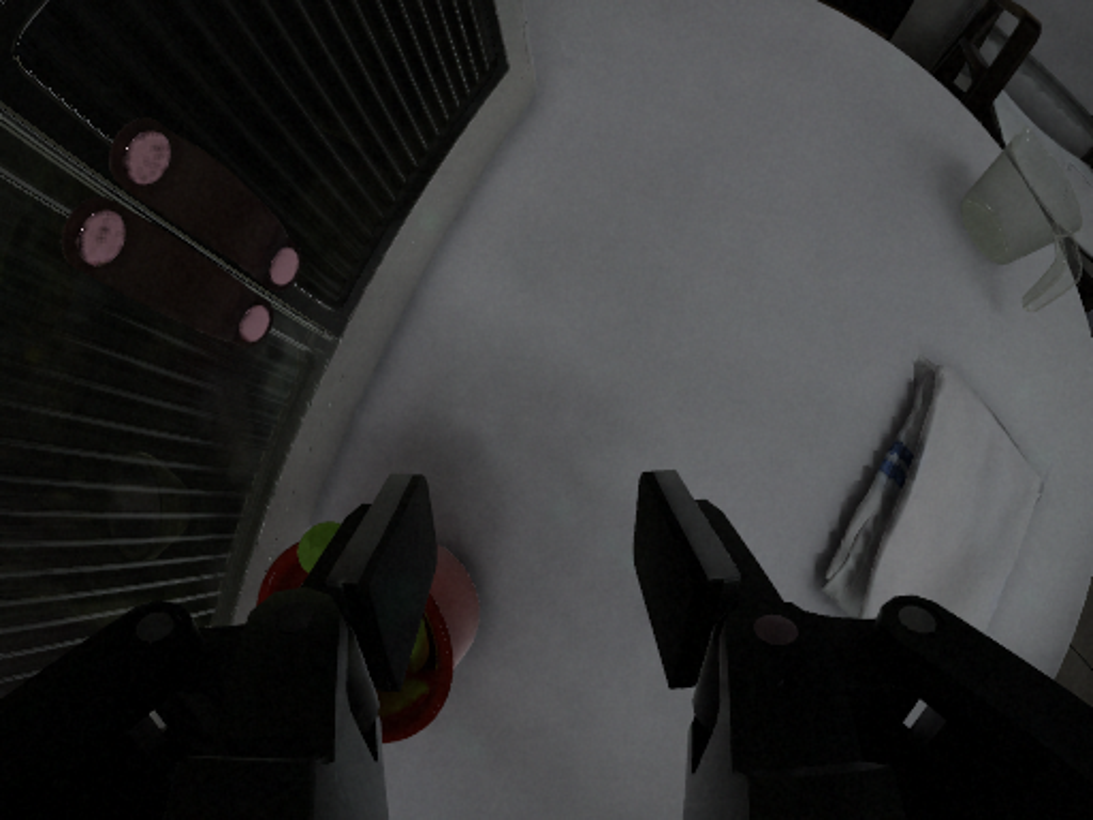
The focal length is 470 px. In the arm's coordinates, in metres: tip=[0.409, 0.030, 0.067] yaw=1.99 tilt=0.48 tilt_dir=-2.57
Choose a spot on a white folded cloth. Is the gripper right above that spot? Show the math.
White folded cloth: pixel (944, 498)
Going straight down, the gripper lands at: (566, 494)
Offset right in the picture ≈ 0.221 m
Offset up in the picture ≈ -0.014 m
Picture right, in the arm's axes = (cos(yaw), sin(yaw)) = (cos(1.99), sin(1.99)) = (-0.407, 0.913)
Picture up, in the arm's axes = (-sin(yaw), cos(yaw)) = (-0.913, -0.407)
Move = offset right × picture right + offset up × picture up = 0.221 × (-0.407, 0.913) + (-0.014) × (-0.913, -0.407) = (-0.077, 0.207) m
Target = tip + move = (0.409, 0.030) + (-0.077, 0.207) = (0.332, 0.237) m
Distance to move = √((-0.077)² + 0.207²) = 0.221 m
Lined up (within 0.02 m)? 0.221 ≥ 0.02, so no
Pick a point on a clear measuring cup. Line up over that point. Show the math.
Clear measuring cup: pixel (1019, 191)
Going straight down, the gripper lands at: (566, 494)
Offset right in the picture ≈ 0.310 m
Offset up in the picture ≈ 0.176 m
Picture right, in the arm's axes = (cos(yaw), sin(yaw)) = (cos(1.99), sin(1.99)) = (-0.407, 0.913)
Picture up, in the arm's axes = (-sin(yaw), cos(yaw)) = (-0.913, -0.407)
Move = offset right × picture right + offset up × picture up = 0.310 × (-0.407, 0.913) + 0.176 × (-0.913, -0.407) = (-0.287, 0.211) m
Target = tip + move = (0.409, 0.030) + (-0.287, 0.211) = (0.122, 0.241) m
Distance to move = √((-0.287)² + 0.211²) = 0.356 m
Already lined up (within 0.02 m)? 0.356 ≥ 0.02, so no
